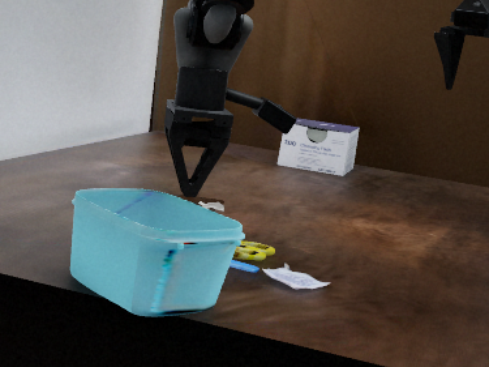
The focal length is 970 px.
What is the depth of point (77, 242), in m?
0.75
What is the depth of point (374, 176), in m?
1.47
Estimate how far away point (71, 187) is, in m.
1.12
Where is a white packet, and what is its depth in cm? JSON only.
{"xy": [288, 278], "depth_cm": 82.0}
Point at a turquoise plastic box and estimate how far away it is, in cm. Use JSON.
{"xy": [184, 255], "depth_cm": 68.4}
